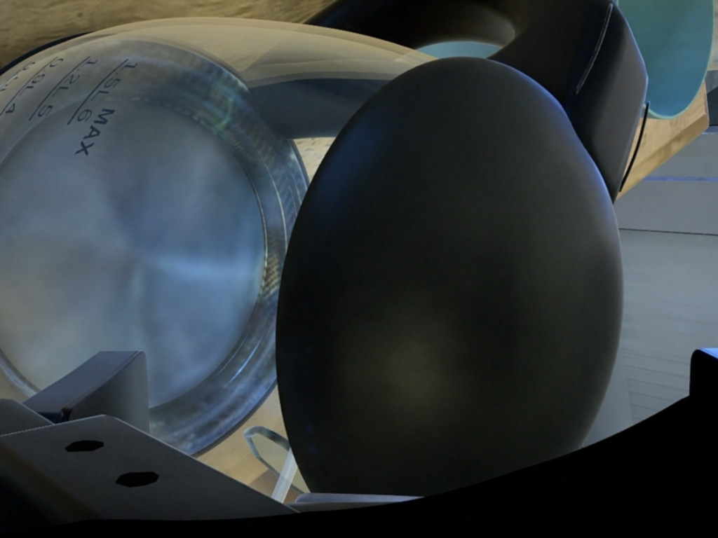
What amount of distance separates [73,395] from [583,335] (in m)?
0.113

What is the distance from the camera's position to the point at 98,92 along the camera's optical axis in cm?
19.7

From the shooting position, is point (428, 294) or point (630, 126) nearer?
point (428, 294)

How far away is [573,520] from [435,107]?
148 mm

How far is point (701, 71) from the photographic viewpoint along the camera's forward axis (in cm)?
38.1

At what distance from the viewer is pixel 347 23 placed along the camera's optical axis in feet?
1.024

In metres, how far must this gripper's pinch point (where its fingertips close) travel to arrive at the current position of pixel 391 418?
0.010

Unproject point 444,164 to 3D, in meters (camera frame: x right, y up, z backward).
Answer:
(0.016, 0.020, -0.156)

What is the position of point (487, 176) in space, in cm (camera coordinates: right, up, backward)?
(2.5, 1.8, -16.0)

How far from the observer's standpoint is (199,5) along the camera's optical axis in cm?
34.5

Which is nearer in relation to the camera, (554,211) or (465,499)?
(465,499)

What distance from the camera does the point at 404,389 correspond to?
0.497 feet

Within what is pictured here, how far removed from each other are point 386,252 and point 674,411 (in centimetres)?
13.3

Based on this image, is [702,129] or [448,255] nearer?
[448,255]

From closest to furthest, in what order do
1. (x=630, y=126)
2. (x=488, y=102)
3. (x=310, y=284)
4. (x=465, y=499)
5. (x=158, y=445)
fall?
(x=465, y=499) < (x=158, y=445) < (x=310, y=284) < (x=488, y=102) < (x=630, y=126)

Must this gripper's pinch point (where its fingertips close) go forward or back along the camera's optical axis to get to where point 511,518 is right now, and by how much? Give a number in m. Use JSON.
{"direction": "back", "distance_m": 0.128}

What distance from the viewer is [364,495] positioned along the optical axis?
0.071m

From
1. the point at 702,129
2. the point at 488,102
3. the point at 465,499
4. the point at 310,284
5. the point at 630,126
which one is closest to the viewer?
the point at 465,499

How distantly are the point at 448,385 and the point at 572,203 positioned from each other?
0.050 metres

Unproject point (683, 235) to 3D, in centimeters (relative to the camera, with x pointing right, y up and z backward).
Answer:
(73.5, 7.6, -187.6)

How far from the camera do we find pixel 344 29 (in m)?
0.313

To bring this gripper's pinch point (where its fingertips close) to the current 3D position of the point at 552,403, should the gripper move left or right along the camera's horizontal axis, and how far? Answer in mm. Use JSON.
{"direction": "right", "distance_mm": 31}

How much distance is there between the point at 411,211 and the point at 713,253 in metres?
1.860

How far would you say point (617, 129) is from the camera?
20.4 centimetres

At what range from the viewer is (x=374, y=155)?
0.153 meters

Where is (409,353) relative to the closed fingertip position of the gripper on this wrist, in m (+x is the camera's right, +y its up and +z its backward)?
(0.000, 0.006, -0.005)

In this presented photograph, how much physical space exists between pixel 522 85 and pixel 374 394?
0.251 ft
